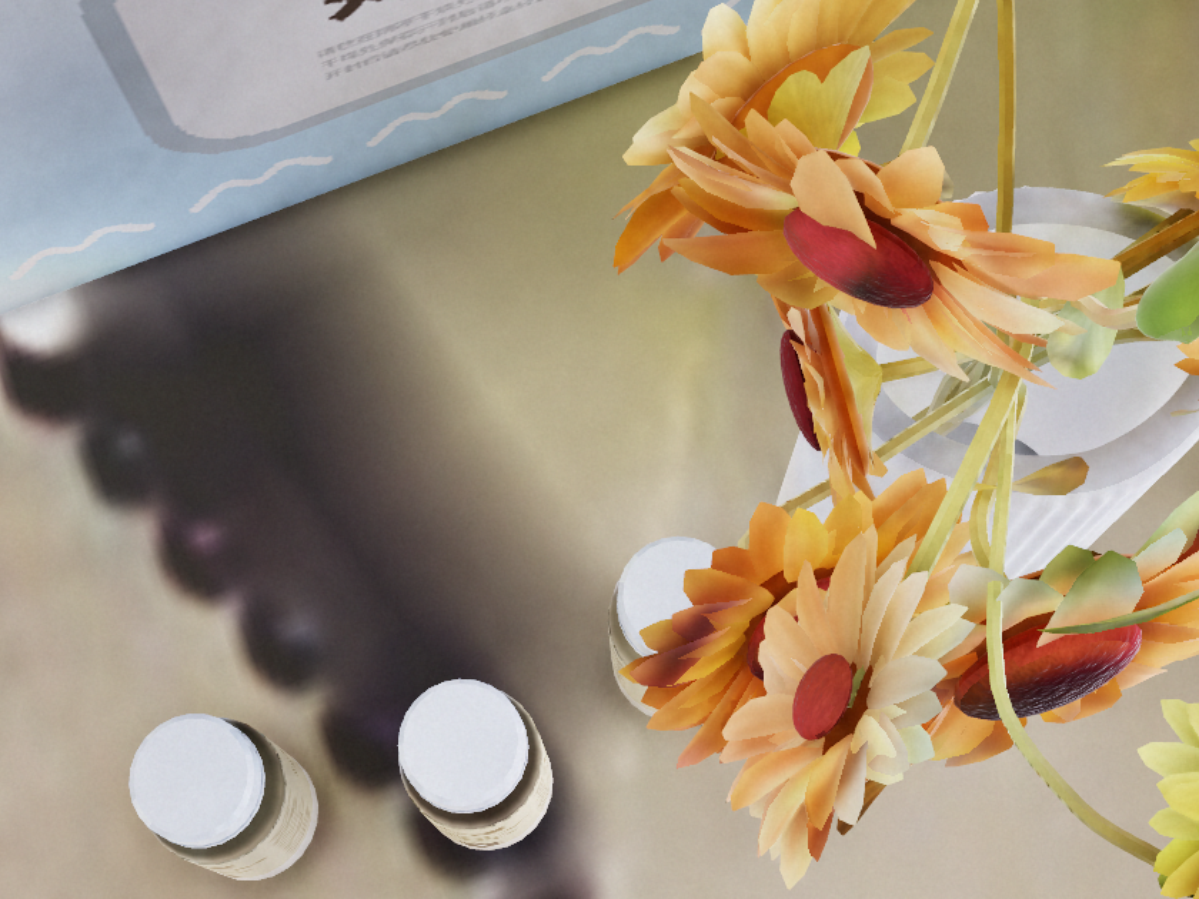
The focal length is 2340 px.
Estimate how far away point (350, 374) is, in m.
0.753
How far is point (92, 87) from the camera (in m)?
0.642
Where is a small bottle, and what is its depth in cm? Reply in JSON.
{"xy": [470, 749], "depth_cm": 60.7}
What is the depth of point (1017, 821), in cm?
69.8
